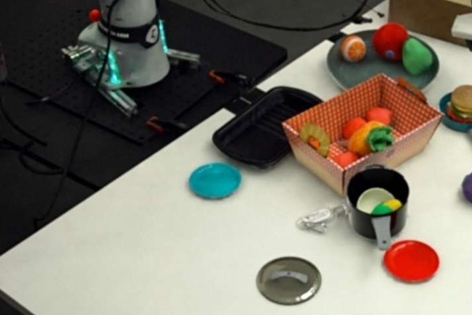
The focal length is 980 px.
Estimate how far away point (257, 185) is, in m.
1.88
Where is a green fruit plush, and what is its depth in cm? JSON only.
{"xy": [412, 49], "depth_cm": 212.6}
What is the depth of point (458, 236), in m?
1.80
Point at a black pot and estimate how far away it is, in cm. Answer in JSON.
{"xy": [398, 190], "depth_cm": 181.1}
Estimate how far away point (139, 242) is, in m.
1.75
